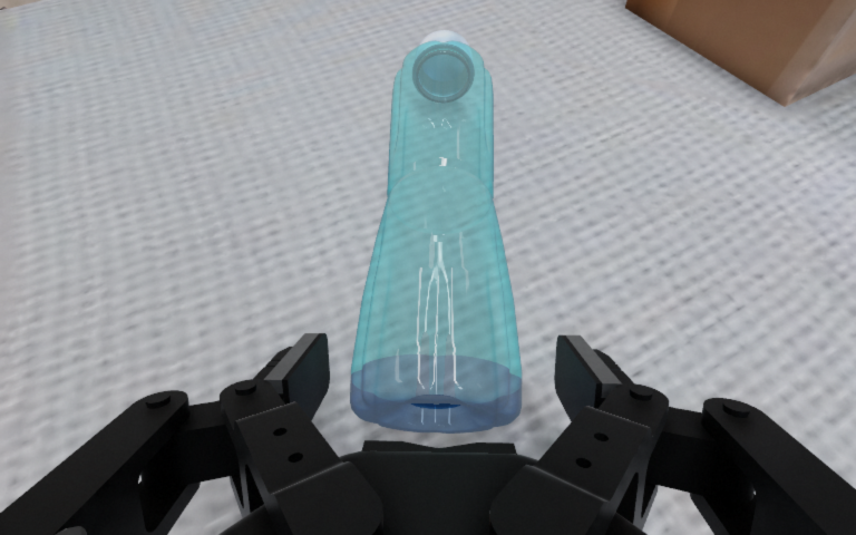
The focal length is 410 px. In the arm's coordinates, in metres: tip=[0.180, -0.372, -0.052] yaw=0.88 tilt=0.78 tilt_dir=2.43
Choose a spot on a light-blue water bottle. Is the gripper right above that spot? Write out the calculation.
Light-blue water bottle: pixel (431, 227)
Going straight down, the gripper lands at: (440, 386)
Error right in the image ≈ -0.004 m
Error up in the image ≈ 0.044 m
Image right, in the arm's axes = (cos(yaw), sin(yaw)) = (cos(0.88), sin(0.88)) = (0.637, 0.771)
Image up, in the arm's axes = (-sin(yaw), cos(yaw)) = (-0.771, 0.637)
Move = error right * image right + error up * image up = -0.004 * (0.637, 0.771) + 0.044 * (-0.771, 0.637) = (-0.036, 0.025) m
Target = tip + move = (0.180, -0.372) + (-0.036, 0.025) = (0.144, -0.347) m
Length of the move = sqrt((-0.036)^2 + 0.025^2) = 0.044 m
Lined up (within 0.02 m)? 0.044 >= 0.02, so no
